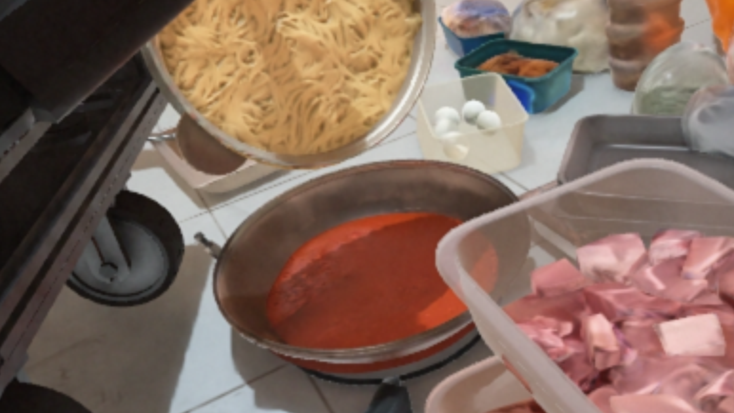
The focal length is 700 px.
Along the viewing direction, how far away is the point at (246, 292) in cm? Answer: 83
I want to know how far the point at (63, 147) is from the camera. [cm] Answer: 76
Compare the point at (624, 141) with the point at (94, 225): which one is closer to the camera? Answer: point at (94, 225)
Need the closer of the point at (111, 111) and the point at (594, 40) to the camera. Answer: point at (111, 111)
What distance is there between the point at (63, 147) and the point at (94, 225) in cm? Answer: 19
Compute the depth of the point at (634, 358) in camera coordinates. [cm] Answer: 52
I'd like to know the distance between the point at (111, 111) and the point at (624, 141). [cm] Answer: 64
